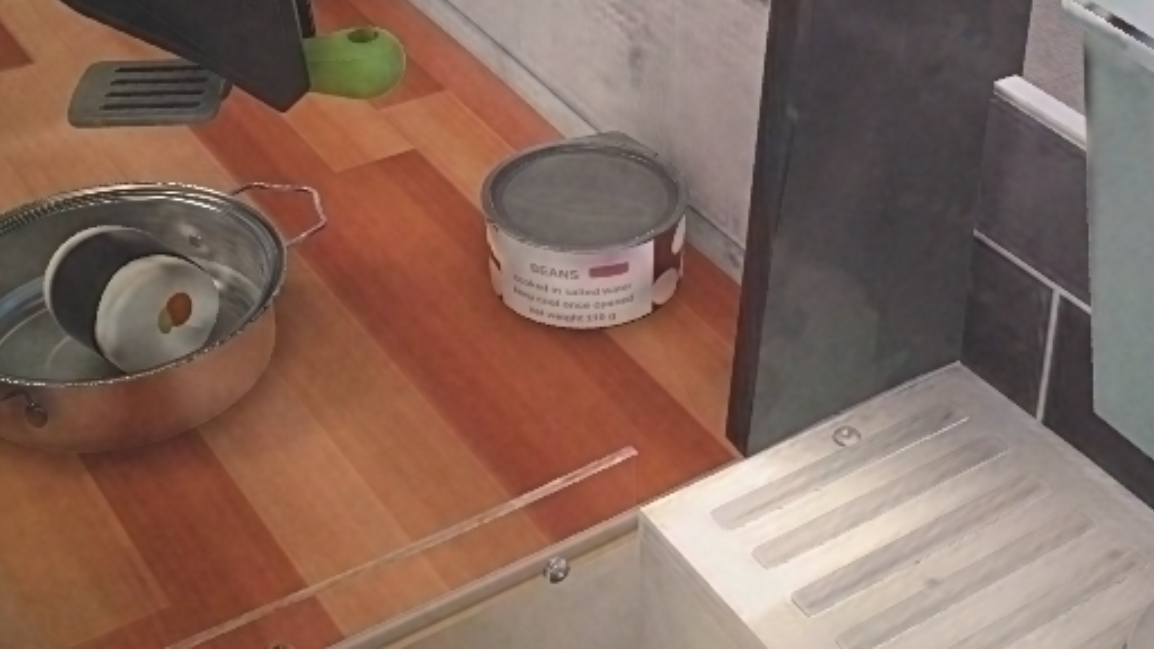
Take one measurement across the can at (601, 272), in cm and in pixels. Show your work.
Actual size ≈ 5.9 cm
Endpoints: (491, 274), (682, 272)
Size in pixels = √((682 - 491)² + (274 - 272)²) = 191 px
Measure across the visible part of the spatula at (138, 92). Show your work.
Actual size ≈ 4.4 cm
Endpoints: (72, 95), (229, 90)
Size in pixels = √((229 - 72)² + (95 - 90)²) = 157 px
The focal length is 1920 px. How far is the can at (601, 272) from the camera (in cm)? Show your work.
Depth = focal length · actual size / size in pixels = 1920 · 5.9 / 191 = 59.3 cm
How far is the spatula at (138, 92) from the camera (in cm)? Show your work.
Depth = focal length · actual size / size in pixels = 1920 · 4.4 / 157 = 53.8 cm
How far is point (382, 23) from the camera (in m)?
0.746
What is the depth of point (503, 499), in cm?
52.1
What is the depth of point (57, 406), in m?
0.514
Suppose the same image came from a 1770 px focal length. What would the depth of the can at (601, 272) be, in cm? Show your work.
Depth = focal length · actual size / size in pixels = 1770 · 5.9 / 191 = 54.7 cm
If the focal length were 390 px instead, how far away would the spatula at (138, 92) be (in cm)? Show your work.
Depth = focal length · actual size / size in pixels = 390 · 4.4 / 157 = 10.9 cm
